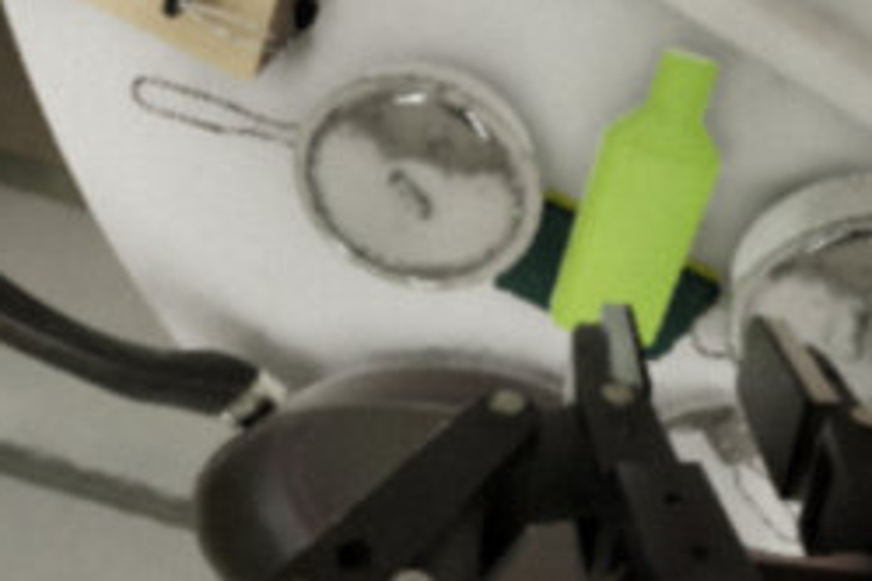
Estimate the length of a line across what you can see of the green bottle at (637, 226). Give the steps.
True span ≈ 4.2 cm
Opposite edges: (578, 208), (689, 242)
Apparent span = √((689 − 578)² + (242 − 208)²) = 116 px
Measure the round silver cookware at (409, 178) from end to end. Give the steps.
True span ≈ 9.3 cm
Opposite edges: (308, 128), (524, 236)
Apparent span = √((524 − 308)² + (236 − 128)²) = 241 px
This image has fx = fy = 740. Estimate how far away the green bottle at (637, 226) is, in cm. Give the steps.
Depth = focal length × true span ÷ apparent span = 740 × 4.2 ÷ 116 = 26.8 cm
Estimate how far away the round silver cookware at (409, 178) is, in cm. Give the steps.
Depth = focal length × true span ÷ apparent span = 740 × 9.3 ÷ 241 = 28.6 cm
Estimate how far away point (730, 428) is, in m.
0.37
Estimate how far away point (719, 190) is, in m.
0.29
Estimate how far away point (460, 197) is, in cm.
28.3
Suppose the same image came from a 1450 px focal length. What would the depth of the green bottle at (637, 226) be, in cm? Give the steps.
Depth = focal length × true span ÷ apparent span = 1450 × 4.2 ÷ 116 = 52.5 cm
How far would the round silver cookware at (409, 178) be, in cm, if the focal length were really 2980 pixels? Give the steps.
Depth = focal length × true span ÷ apparent span = 2980 × 9.3 ÷ 241 = 115.0 cm
